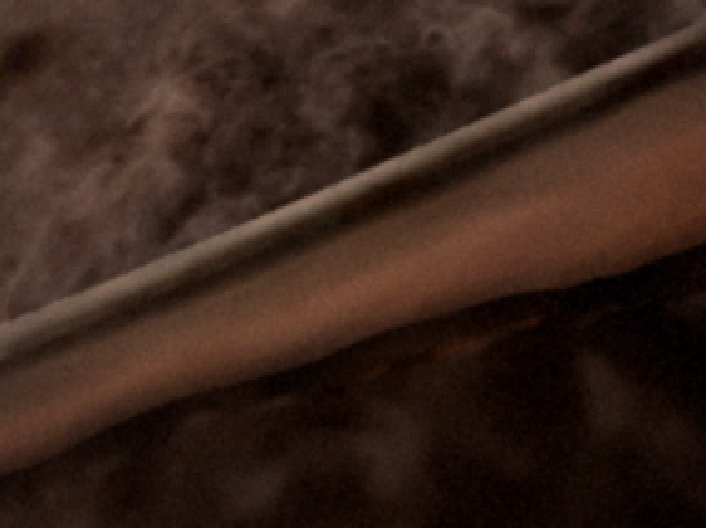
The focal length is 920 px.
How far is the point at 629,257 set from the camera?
0.116m

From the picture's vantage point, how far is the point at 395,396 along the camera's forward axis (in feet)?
0.324

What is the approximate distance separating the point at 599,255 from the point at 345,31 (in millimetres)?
142

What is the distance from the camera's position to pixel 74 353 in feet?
0.278

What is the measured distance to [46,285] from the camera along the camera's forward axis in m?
0.209

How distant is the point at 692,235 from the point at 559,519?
44 millimetres

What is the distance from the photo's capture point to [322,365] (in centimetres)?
10.2

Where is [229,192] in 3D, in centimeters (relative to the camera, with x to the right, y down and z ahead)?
(-2.7, -1.5, 20.5)

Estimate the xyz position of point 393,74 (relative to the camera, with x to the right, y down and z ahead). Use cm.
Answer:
(1.0, -4.4, 22.3)

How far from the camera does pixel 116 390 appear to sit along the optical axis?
3.65 inches

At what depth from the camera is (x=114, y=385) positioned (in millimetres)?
92

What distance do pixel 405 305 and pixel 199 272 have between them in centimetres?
2.8

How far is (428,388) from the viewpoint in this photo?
3.92 inches

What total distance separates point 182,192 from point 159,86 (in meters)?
0.038

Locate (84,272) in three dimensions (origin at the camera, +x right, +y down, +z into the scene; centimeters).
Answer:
(-6.0, 0.2, 20.7)

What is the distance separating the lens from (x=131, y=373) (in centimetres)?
9.1
